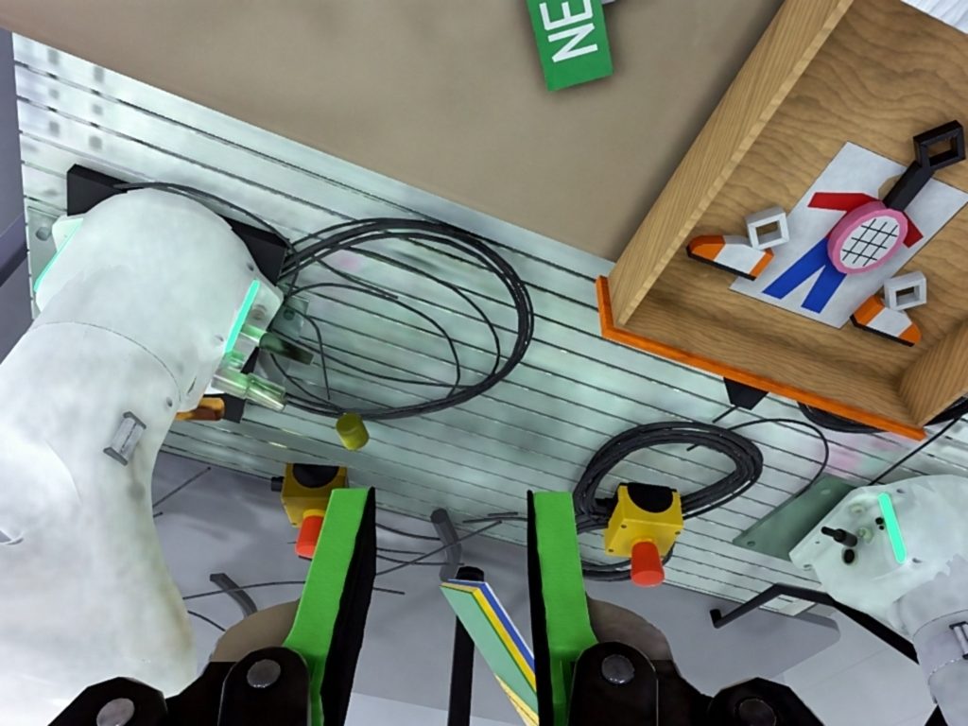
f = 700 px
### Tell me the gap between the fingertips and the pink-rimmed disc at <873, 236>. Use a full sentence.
Right now, the pink-rimmed disc is 33.0 centimeters from the gripper tips.

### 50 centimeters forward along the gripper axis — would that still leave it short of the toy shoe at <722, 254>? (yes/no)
no

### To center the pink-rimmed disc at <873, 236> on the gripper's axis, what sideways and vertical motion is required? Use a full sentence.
The alignment correction needed for the pink-rimmed disc at <873, 236> in gripper coordinates is 21.5 centimeters to the right and 1.6 centimeters down.

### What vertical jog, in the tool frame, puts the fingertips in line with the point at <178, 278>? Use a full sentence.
For the arm to point straight at the point at <178, 278>, its up/down shift in the tool frame is 8.7 centimeters down.

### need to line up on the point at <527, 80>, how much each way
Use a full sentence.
In the plane at right angles to the fingers, the tool must move to align with the point at <527, 80> by 2.8 centimeters to the right and 6.1 centimeters up.

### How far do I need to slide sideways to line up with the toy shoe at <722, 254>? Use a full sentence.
The lateral move that lines the hand up with the toy shoe at <722, 254> is 13.8 centimeters to the right.

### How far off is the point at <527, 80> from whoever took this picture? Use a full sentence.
Along the camera's viewing axis, the point at <527, 80> is 34.1 centimeters out.

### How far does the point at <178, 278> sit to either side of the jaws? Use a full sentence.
Taken left-right from the claw, the point at <178, 278> is located 21.9 centimeters to the left.

